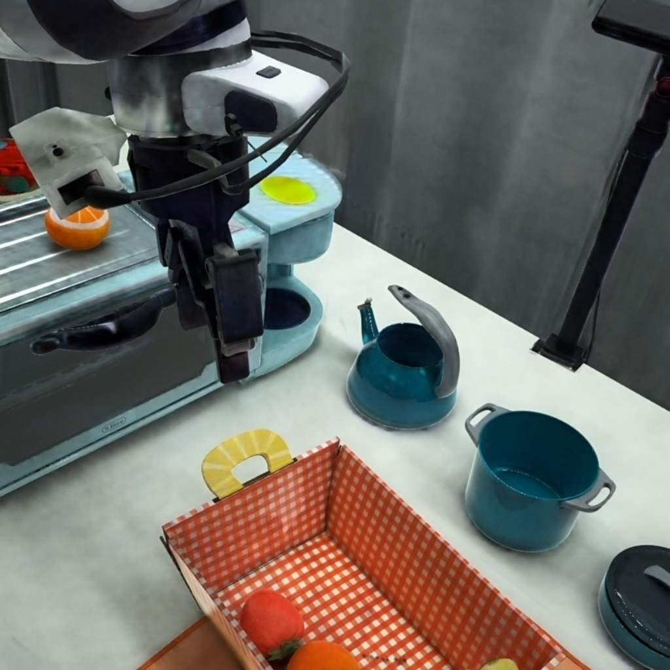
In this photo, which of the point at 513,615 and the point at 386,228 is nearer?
the point at 513,615

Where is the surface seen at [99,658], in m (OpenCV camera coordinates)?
(-0.186, 0.256, 0.624)

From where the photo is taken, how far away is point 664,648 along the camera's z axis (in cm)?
64.4

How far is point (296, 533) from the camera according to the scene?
0.704 metres

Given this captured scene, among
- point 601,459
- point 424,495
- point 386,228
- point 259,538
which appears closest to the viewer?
point 259,538

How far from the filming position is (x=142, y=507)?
2.439 feet

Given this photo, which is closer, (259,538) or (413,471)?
(259,538)

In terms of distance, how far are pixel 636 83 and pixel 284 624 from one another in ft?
2.376

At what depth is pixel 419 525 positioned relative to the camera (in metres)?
0.640

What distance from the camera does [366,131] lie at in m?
1.429

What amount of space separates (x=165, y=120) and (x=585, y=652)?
0.547 m

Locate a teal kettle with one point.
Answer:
(415, 394)

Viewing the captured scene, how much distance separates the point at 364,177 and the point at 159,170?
1.032 m

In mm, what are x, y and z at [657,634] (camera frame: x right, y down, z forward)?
(267, 247, 650)

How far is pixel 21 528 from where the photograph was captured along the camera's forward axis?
2.335ft

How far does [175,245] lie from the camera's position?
53.8 cm

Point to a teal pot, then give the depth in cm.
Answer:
(541,472), 81.6 cm

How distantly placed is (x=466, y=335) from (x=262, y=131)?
0.609m

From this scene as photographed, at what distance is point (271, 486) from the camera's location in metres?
0.664
